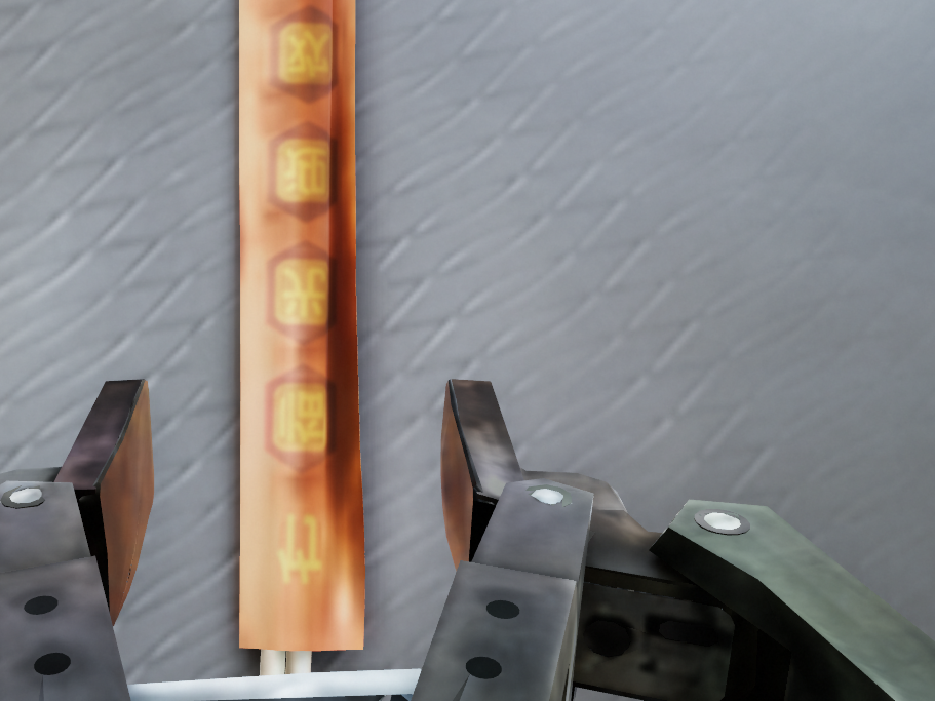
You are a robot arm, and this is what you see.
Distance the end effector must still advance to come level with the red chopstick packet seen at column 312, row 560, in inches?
1.3 inches

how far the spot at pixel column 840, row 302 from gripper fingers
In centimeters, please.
13.3 centimeters

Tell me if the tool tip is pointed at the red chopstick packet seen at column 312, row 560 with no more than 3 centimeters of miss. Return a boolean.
false

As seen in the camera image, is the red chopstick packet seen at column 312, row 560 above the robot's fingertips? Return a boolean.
false

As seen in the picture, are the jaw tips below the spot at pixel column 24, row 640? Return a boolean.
false

